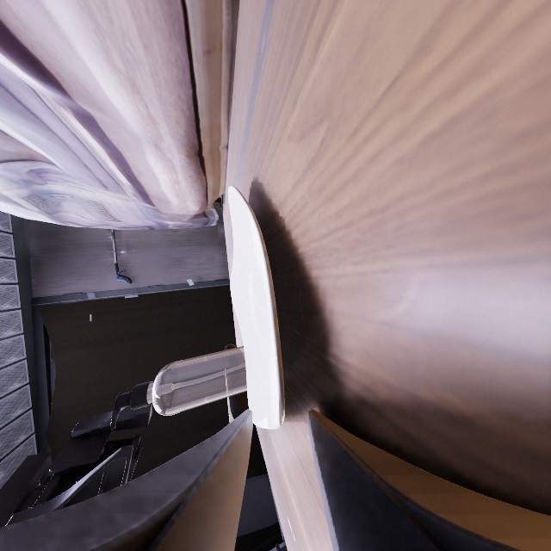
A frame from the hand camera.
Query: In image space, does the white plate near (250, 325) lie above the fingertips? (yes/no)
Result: Yes.
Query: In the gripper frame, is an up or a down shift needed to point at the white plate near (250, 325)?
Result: It's down in the gripper's frame.
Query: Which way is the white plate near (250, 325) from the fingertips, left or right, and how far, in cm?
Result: Maybe 3.7 centimeters to the left.
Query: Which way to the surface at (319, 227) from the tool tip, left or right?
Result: right
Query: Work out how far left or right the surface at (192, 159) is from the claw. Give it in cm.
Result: Something like 16.0 centimeters to the left.
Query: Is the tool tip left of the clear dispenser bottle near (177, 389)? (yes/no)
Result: no
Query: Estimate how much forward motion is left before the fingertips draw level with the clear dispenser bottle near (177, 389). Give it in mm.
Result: About 122 millimeters.
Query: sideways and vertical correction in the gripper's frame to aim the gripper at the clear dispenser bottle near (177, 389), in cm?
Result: Shift 13.7 centimeters to the left and 11.6 centimeters down.
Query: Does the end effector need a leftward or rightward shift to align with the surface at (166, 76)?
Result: Left for the surface at (166, 76).
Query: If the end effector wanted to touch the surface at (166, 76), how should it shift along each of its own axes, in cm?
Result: The hand-frame displacement from the fingertips to the surface at (166, 76) is 12.4 centimeters to the left, 26.4 centimeters up and 16.8 centimeters forward.
